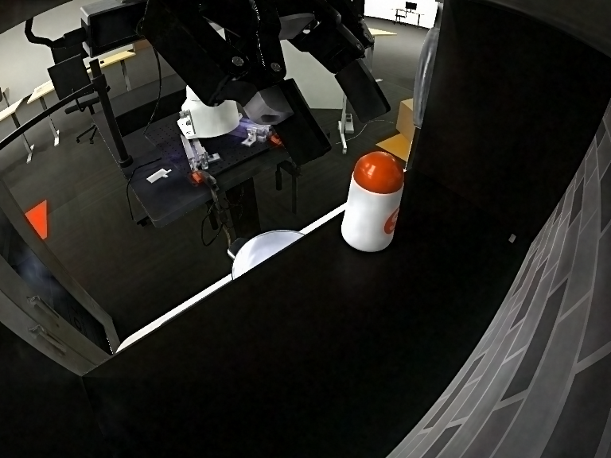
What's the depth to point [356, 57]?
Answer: 15.6 centimetres
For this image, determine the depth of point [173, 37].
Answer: 9.4 centimetres
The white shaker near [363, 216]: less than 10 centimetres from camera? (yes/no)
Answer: no
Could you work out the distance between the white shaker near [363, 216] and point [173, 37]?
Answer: 13.1 centimetres
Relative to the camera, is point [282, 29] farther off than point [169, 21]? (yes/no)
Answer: yes
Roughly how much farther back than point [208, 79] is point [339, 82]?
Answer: 6.4 centimetres
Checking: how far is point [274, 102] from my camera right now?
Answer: 11.5 centimetres
